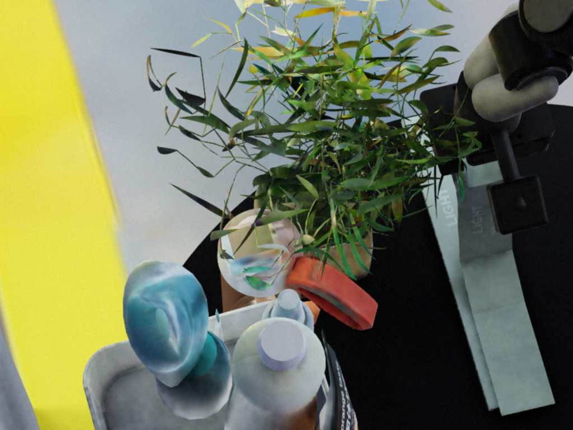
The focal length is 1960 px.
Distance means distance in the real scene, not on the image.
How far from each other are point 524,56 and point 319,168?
0.800 ft

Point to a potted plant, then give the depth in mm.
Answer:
(335,188), 1477 mm

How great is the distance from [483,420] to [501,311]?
103mm

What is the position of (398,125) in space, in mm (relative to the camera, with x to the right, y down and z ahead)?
(108, -86, 1878)

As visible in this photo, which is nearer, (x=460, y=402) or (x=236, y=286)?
(x=236, y=286)

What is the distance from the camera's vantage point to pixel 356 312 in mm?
1595

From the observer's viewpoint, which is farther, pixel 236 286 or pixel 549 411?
pixel 549 411

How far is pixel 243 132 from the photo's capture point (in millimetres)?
1617

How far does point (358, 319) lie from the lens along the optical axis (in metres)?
1.602

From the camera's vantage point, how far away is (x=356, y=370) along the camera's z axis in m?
1.787

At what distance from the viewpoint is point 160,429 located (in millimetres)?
1552

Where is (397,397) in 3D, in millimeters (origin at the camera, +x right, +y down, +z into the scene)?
(100, 166, 1777)

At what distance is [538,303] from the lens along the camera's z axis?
1.811 meters

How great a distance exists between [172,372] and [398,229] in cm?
45.5

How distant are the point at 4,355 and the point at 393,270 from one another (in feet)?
1.529

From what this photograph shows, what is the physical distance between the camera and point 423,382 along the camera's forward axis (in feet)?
5.848

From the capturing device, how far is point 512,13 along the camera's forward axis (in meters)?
1.543

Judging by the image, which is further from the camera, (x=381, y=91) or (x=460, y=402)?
(x=460, y=402)
